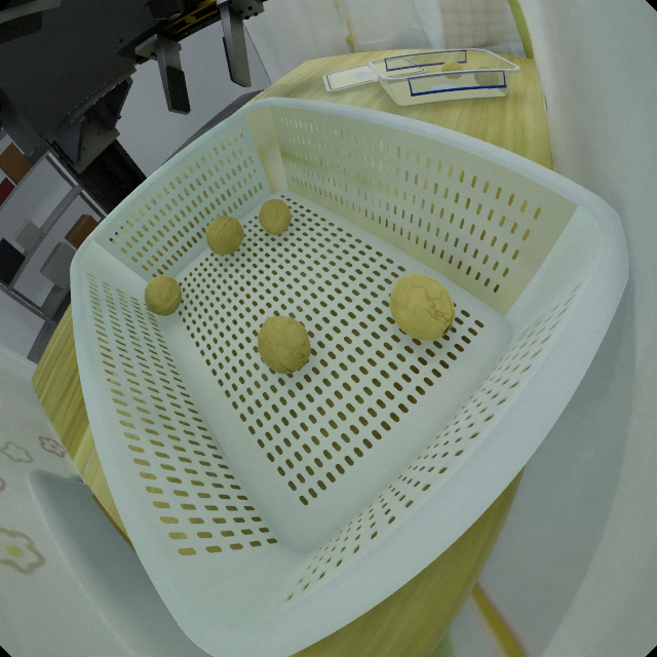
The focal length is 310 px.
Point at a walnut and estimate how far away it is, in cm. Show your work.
Position in the image: (284, 349)
Edges: (284, 316), (284, 373)
Size in pixels = 373 − 316 = 57 px
Real size ≈ 3.7 cm
Depth = focal length × real size / size in pixels = 310 × 3.7 / 57 = 20.1 cm
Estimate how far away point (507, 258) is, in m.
0.163
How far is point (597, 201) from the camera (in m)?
0.101
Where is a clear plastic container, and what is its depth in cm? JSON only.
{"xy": [410, 72], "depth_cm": 40.5}
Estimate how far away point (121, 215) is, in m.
0.245
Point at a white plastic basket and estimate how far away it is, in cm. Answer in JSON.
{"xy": [546, 277], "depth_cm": 14.5}
